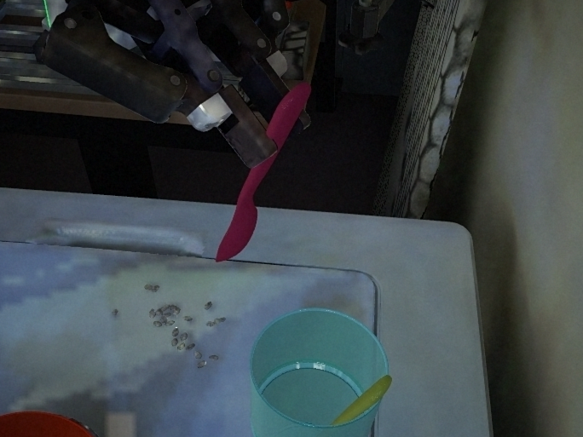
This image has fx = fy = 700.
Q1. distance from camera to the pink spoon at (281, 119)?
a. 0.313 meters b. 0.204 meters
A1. a.

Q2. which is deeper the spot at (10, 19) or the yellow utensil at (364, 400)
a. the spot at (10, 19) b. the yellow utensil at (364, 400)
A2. a.

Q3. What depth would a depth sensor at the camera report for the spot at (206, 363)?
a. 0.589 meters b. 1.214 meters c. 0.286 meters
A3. a.

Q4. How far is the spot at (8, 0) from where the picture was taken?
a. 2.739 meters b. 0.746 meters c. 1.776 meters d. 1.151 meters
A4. d.

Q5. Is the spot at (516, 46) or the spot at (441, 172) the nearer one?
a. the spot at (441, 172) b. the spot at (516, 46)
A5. b.

